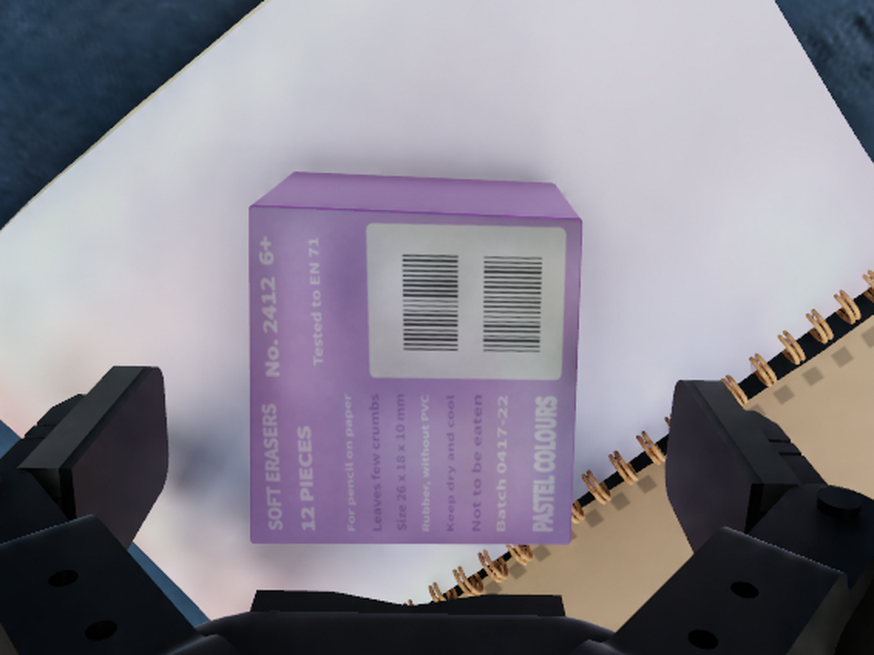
<question>What's the purple box's width? Answer in metres.</question>
<answer>approx. 0.061 m</answer>
<question>Range to the purple box? Answer in metres.</question>
<answer>approx. 0.163 m</answer>
